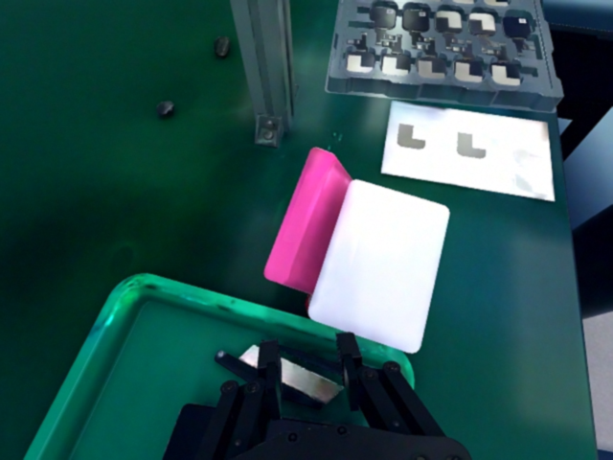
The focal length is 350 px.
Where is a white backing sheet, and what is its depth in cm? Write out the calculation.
Pixel: (523, 151)
Endpoints: (386, 137), (551, 161)
Size in the image = √((551 - 386)² + (161 - 137)²) = 167 px
Physical size ≈ 19.1 cm
Distance from the camera = focal length · physical size / size in the image = 350 · 19.1 / 167 = 40.0 cm
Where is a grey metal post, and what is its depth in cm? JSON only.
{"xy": [279, 96], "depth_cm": 38.4}
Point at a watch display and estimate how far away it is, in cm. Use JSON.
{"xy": [506, 71], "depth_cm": 45.1}
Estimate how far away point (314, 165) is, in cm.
25.5
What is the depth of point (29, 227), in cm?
38.4
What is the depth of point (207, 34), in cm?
51.2
